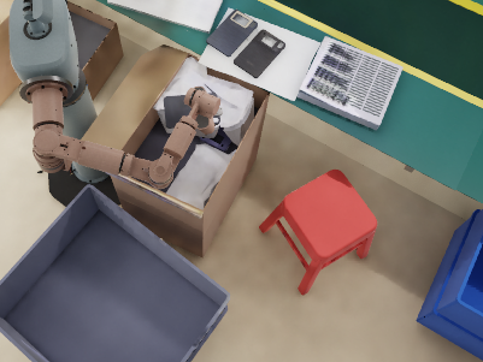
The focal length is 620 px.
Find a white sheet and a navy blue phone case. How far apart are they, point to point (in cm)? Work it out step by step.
White sheet: pixel (290, 66), depth ~ 242.8 cm
Navy blue phone case: pixel (224, 34), depth ~ 248.8 cm
Offset across the image ~ 29.0 cm
Depth offset = 248.8 - 242.8 = 6.0 cm
Total distance = sqrt(offset across the image**2 + depth offset**2) = sqrt(29.0**2 + 6.0**2) = 29.6 cm
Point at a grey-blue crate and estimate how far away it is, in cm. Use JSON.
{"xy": [71, 295], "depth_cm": 247.6}
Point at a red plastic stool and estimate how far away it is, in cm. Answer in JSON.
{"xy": [328, 213], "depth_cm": 243.2}
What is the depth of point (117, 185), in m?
2.412
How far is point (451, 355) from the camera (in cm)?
259.6
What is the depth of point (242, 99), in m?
2.420
